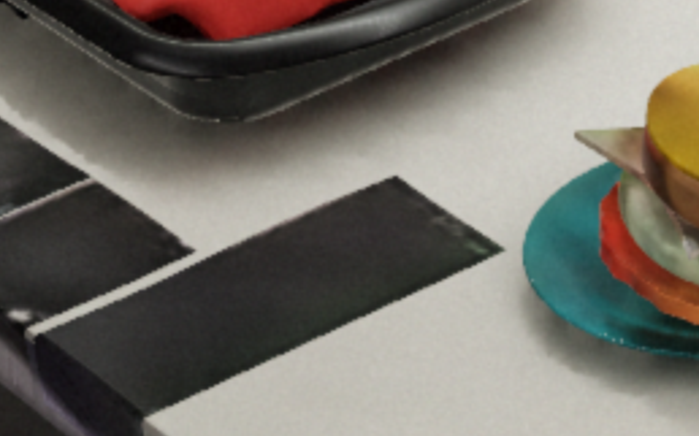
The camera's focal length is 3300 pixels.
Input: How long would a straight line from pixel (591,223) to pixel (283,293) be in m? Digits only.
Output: 0.08
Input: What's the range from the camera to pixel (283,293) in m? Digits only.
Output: 0.82
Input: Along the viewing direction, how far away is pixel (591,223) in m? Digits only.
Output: 0.82
